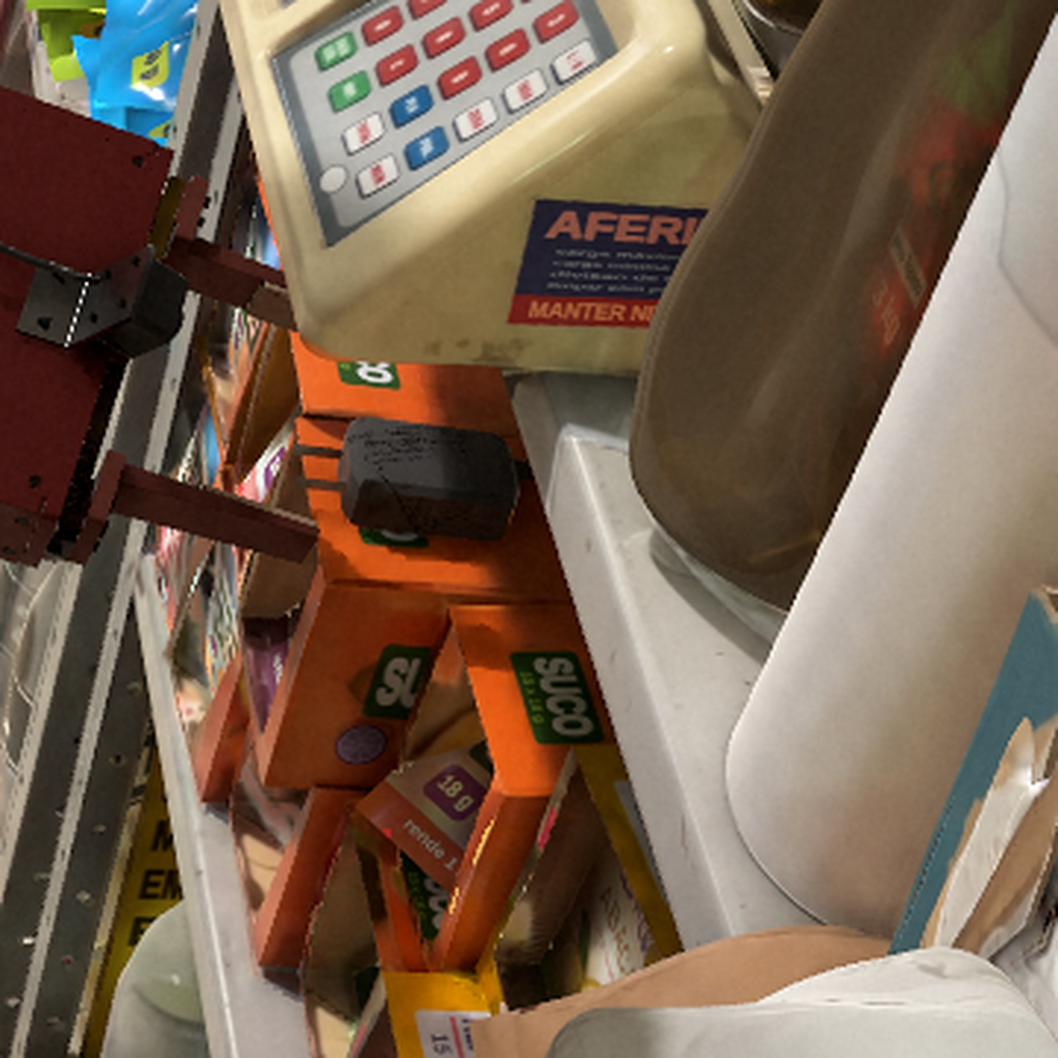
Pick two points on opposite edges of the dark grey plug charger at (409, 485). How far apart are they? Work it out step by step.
Real span ≈ 4.3 cm
Endpoints: (404, 534), (417, 423)
Apparent span = √((417 − 404)² + (534 − 423)²) = 112 px
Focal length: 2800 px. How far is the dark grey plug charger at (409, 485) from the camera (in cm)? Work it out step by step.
Distance = focal length × real span ÷ apparent span = 2800 × 4.3 ÷ 112 = 107.5 cm
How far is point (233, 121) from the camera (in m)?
1.160
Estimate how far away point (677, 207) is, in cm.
75.0
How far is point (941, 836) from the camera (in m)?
0.555
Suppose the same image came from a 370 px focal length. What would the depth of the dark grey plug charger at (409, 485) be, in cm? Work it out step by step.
Distance = focal length × real span ÷ apparent span = 370 × 4.3 ÷ 112 = 14.2 cm
